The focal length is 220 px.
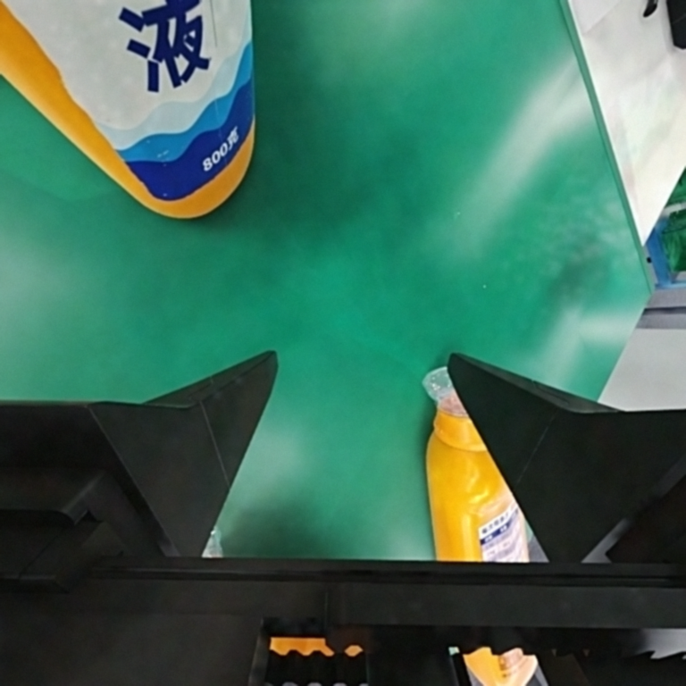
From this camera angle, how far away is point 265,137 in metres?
0.16

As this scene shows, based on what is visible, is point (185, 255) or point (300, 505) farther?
point (300, 505)

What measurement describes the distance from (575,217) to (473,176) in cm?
20.5

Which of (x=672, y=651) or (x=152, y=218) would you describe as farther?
(x=152, y=218)

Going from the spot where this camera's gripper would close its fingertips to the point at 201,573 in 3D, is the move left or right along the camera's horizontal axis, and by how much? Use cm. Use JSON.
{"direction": "left", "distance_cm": 3.4}

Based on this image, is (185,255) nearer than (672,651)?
No

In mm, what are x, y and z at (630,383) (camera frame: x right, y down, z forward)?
(1128, 160, 859)

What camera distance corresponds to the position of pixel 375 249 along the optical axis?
197 mm

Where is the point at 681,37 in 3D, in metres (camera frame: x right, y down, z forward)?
(0.619, -0.559, 0.401)

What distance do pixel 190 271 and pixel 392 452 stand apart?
0.753ft

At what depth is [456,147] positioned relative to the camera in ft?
0.73

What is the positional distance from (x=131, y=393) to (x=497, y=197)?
0.39 metres

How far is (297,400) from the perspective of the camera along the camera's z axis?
0.18m

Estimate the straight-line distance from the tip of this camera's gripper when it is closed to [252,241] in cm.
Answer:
12.3

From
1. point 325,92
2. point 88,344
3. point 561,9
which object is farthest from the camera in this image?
point 561,9

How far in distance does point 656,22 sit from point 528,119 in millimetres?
471

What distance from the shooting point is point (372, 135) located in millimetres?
188

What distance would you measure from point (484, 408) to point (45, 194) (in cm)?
24.5

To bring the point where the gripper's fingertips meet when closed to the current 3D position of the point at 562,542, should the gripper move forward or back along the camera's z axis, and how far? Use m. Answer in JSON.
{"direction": "back", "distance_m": 0.052}

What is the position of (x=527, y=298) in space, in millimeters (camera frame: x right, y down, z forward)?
(238, -57, 282)

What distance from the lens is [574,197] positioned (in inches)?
12.08

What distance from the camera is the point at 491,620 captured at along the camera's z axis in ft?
0.08

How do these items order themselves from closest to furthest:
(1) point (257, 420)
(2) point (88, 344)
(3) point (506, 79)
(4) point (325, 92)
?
(1) point (257, 420), (2) point (88, 344), (4) point (325, 92), (3) point (506, 79)

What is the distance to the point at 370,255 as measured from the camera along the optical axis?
0.640 feet

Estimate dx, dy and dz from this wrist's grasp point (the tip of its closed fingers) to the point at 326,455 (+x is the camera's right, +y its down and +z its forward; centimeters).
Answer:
(-2.4, 9.0, 8.1)

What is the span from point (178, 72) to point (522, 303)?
1.153 feet

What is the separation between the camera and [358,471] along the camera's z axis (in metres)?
0.20
